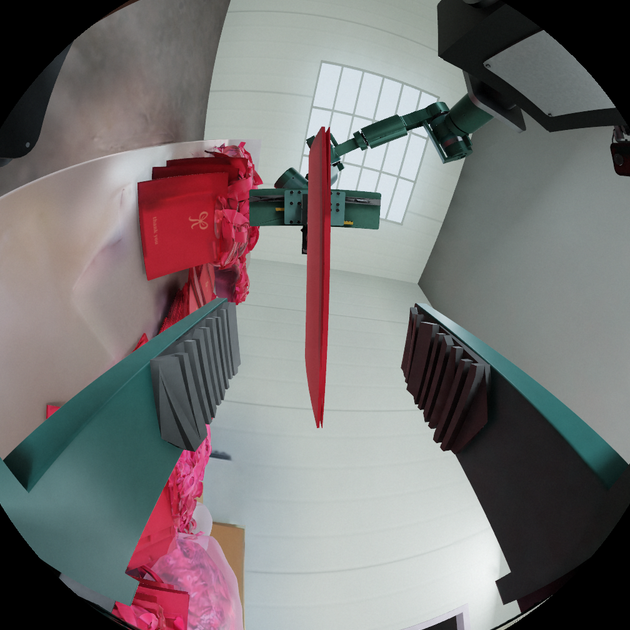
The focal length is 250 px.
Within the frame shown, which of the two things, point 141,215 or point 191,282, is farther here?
point 191,282

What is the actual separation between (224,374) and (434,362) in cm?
5.8

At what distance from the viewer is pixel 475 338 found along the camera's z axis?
0.169 feet

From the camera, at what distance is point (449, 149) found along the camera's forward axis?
479 millimetres

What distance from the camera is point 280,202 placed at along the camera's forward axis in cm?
26.2

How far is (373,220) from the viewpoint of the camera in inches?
10.65

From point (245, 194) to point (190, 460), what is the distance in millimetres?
448

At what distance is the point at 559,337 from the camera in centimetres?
106.3

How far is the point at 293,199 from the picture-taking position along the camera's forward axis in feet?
0.81

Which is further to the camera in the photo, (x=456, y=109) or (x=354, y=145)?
(x=354, y=145)

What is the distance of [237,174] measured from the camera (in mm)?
349

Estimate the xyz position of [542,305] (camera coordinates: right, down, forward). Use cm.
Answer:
(155.2, -6.4, 123.3)

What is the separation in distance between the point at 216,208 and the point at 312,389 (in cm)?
31.2

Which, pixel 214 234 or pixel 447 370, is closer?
pixel 447 370

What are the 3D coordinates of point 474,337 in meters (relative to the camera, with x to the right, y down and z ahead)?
(0.038, 0.005, 0.052)

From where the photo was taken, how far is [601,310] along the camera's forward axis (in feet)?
2.48

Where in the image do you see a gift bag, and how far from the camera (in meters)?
(317, 197), 0.094 meters

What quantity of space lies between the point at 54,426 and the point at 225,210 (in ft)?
1.23
